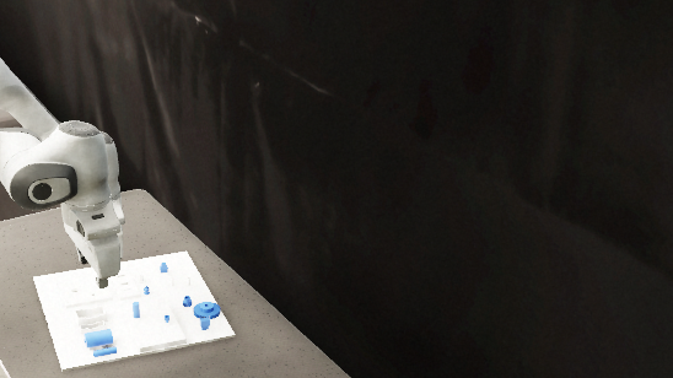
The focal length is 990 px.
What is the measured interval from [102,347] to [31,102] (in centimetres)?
54.4

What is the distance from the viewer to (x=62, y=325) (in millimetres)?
2161

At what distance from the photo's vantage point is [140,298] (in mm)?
2275

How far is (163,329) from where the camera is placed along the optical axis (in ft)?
7.048

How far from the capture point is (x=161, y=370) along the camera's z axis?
6.733 ft

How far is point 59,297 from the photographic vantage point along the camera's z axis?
226.0 cm

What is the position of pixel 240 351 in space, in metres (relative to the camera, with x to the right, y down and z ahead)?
(-0.210, 0.355, 2.126)

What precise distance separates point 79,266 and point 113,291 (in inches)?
6.02

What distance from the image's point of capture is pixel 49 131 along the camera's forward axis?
82.01 inches

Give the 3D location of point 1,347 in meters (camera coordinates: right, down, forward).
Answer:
(-0.726, 0.344, 2.086)

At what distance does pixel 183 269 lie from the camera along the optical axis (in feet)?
7.877

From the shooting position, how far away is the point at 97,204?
168.3 cm

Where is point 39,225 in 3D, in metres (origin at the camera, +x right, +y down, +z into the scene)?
(-0.784, 0.095, 2.566)

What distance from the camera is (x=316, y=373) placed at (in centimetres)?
207.0
